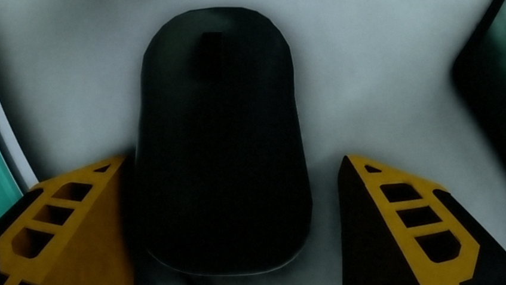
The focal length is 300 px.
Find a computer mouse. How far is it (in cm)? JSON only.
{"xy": [204, 159], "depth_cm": 7.7}
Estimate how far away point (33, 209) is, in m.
0.06
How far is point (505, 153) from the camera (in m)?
0.10
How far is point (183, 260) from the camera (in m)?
0.08
